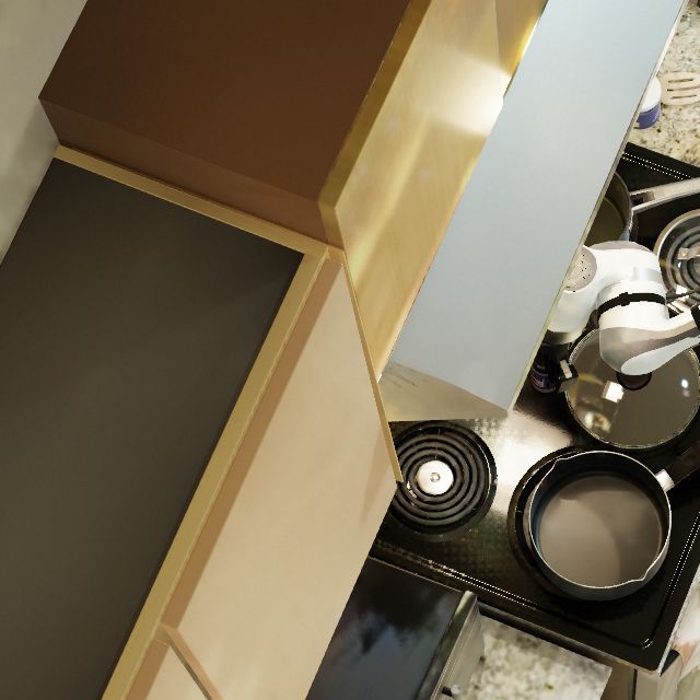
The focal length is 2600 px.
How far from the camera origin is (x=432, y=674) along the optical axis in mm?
3557

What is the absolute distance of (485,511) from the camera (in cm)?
386.3

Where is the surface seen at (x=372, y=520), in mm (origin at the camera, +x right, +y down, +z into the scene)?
(28, 213, 3254)

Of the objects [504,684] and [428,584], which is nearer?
[428,584]

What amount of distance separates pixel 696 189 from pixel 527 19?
889 millimetres

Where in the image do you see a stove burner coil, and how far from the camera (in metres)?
[431,482], 3.874 metres

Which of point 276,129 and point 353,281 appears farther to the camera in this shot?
point 353,281

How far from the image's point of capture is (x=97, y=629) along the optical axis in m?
2.473

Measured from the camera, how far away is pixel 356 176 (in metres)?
2.517

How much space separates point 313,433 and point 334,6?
0.465 metres

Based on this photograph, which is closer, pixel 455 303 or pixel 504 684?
pixel 455 303

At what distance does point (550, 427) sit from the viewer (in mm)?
3899

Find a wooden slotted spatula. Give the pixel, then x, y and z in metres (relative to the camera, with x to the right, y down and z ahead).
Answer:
(667, 97), at (0.503, -0.399, 4.107)

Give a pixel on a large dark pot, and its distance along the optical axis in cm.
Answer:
(615,521), 382.6 cm

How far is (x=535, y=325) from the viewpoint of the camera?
122.59 inches

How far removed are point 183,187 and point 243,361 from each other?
7.83 inches

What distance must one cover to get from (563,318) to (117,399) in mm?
1169

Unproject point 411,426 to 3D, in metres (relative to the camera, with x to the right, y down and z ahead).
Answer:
(0.093, 0.115, 3.919)

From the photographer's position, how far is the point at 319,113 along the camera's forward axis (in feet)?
8.249

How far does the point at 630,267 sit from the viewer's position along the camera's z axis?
11.678 ft
